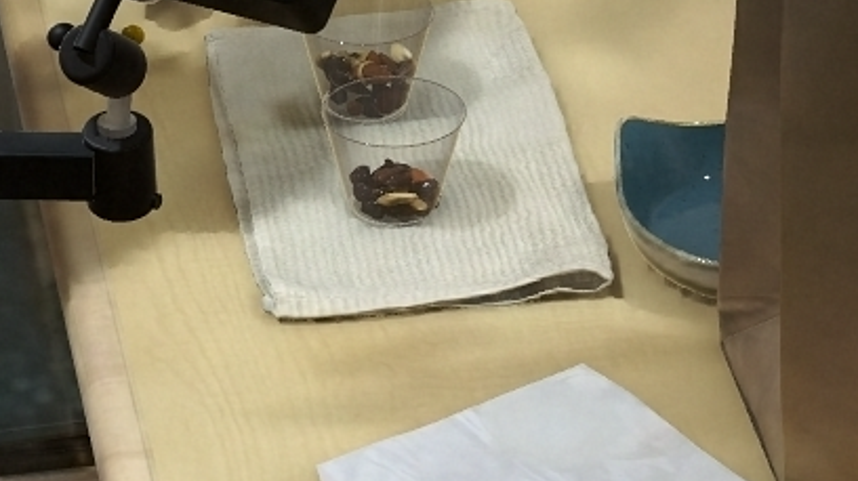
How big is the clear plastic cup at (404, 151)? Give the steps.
Actual size ≈ 7.4 cm
Opposite edges: (332, 151), (453, 151)
Size in pixels = 453 - 332 = 121 px
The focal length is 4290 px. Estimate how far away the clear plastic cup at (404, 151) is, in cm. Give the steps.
Distance = focal length · actual size / size in pixels = 4290 · 7.4 / 121 = 262.4 cm
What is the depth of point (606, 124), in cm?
275.4
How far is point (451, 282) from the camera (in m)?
2.577
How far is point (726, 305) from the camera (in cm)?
249.8
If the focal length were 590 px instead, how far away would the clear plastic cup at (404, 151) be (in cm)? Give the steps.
Distance = focal length · actual size / size in pixels = 590 · 7.4 / 121 = 36.1 cm
